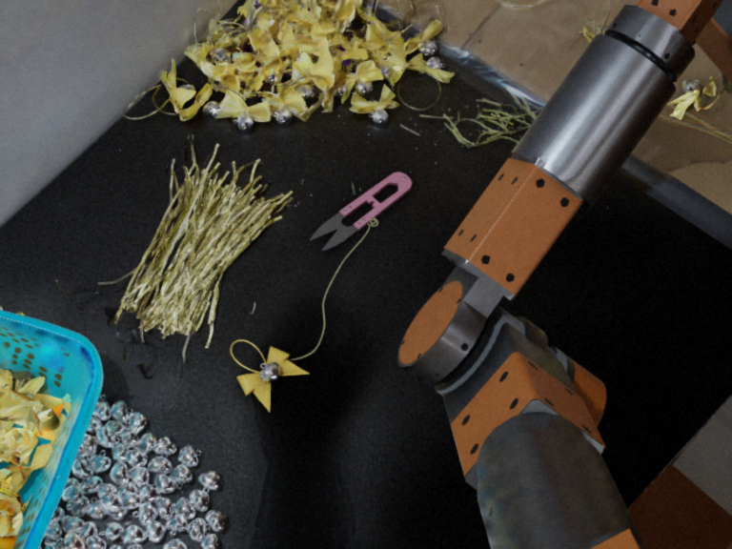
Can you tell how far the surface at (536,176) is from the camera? 30.7 in or so.
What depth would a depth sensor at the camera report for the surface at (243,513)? About 41.2 in.
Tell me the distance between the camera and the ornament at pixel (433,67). Roughly 49.6 in from the viewpoint.
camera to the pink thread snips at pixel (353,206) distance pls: 46.7 in.
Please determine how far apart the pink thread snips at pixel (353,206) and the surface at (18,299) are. Roughly 11.4 in in a straight line.
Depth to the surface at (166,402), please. 42.7 in or so.
